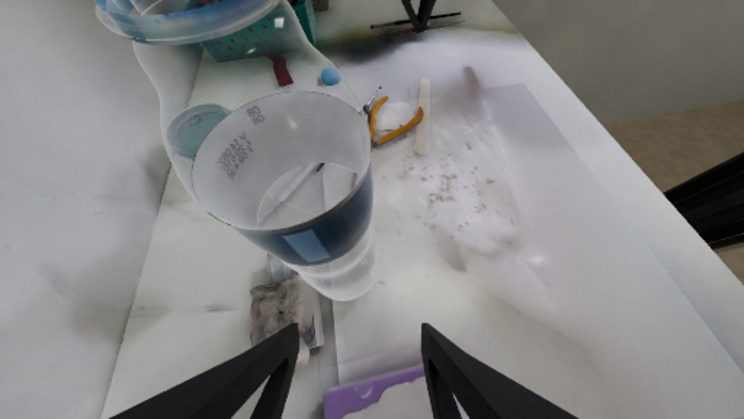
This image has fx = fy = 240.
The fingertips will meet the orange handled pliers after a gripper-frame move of 4.5 cm to the right, 11.7 cm up and 21.4 cm forward.
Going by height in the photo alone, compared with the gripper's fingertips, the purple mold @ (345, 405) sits lower.
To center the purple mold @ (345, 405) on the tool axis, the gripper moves 1.3 cm to the left and 8.7 cm down.
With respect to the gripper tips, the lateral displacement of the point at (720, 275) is 31.4 cm to the right.
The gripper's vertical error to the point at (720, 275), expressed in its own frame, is 2.0 cm down.
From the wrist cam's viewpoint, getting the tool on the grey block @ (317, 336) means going down.
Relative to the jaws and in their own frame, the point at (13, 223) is 23.9 cm to the left, 3.8 cm up and 5.9 cm forward.
